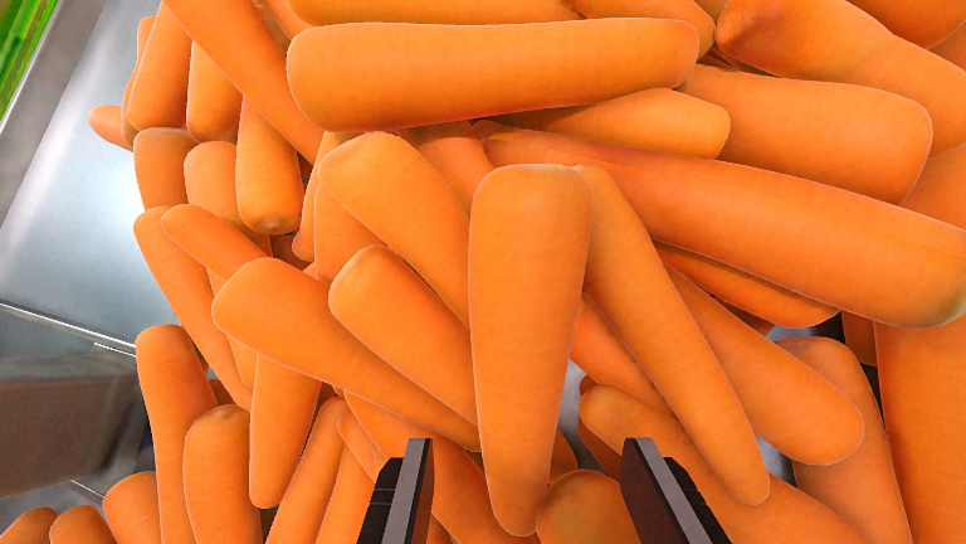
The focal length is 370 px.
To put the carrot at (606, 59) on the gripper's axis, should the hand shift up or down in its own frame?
up
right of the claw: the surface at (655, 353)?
yes
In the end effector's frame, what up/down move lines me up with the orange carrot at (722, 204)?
2.8 inches up
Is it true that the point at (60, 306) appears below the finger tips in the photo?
no
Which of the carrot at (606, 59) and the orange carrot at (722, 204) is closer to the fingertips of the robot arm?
orange carrot
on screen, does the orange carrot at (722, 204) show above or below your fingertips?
above
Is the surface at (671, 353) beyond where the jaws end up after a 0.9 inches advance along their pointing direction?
yes
